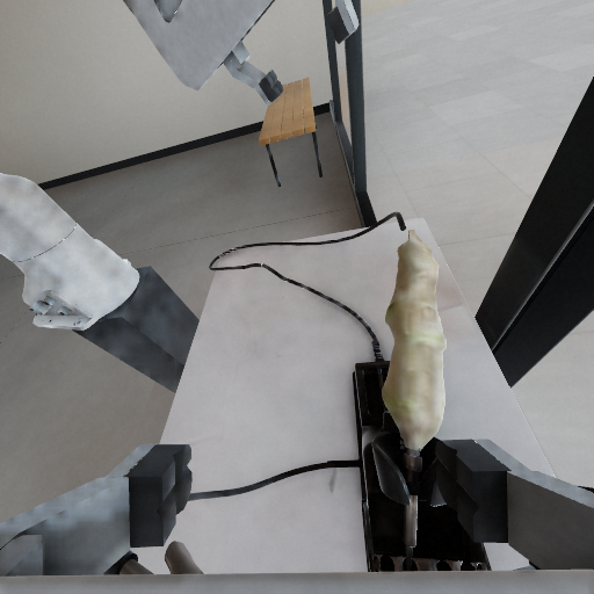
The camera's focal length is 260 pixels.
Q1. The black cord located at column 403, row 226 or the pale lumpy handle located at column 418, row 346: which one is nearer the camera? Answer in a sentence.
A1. That would be the pale lumpy handle.

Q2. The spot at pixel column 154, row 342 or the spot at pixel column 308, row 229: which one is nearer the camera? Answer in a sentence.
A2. That would be the spot at pixel column 154, row 342.

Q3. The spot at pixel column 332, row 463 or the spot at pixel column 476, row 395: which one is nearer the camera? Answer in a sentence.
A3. That would be the spot at pixel column 332, row 463.

